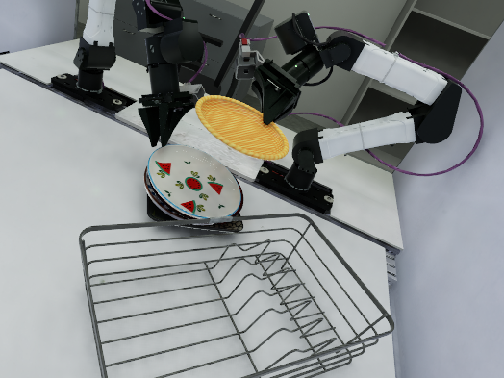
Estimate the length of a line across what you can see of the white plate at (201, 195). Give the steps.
Actual size: about 20.2 cm
Edge pixels: (148, 159), (239, 205)
Apparent size = sqrt((239 - 148)^2 + (205 - 159)^2) = 102 px
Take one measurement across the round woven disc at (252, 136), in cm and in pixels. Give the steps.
Actual size: about 17.6 cm
Edge pixels: (198, 100), (283, 156)
Apparent size = sqrt((283 - 198)^2 + (156 - 100)^2) = 102 px
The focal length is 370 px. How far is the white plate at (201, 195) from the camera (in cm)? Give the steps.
Distance = focal length * actual size / apparent size = 370 * 20.2 / 102 = 73.3 cm
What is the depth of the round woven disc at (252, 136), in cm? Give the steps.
Distance = focal length * actual size / apparent size = 370 * 17.6 / 102 = 63.8 cm
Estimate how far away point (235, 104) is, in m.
0.704
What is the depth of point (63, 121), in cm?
88.7
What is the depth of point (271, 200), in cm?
89.0
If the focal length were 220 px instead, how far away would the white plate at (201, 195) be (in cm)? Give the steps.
Distance = focal length * actual size / apparent size = 220 * 20.2 / 102 = 43.6 cm
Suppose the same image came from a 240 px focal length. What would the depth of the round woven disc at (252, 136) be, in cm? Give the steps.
Distance = focal length * actual size / apparent size = 240 * 17.6 / 102 = 41.4 cm
